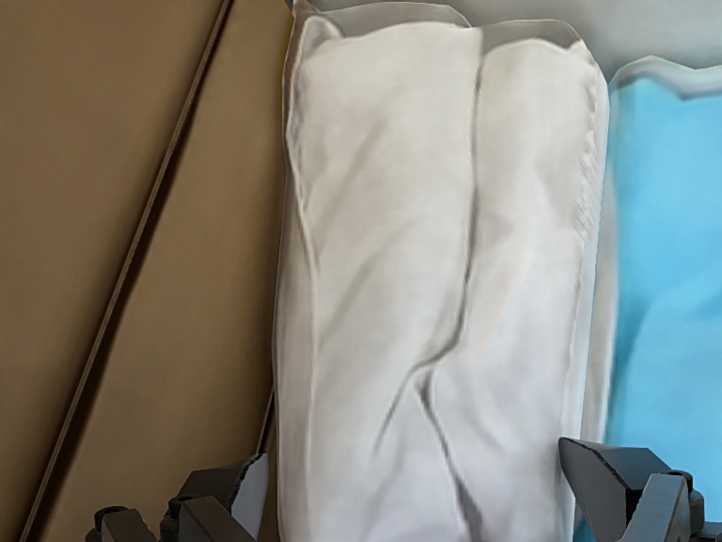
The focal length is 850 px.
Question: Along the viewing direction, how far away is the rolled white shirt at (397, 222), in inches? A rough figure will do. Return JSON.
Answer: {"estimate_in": 10}

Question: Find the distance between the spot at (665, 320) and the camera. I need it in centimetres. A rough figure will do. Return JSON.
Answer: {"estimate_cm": 26}

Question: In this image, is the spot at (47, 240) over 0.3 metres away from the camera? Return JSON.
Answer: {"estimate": false}

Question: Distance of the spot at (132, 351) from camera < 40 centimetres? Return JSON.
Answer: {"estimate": true}

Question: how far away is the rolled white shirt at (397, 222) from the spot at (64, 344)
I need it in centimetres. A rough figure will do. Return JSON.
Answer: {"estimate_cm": 11}

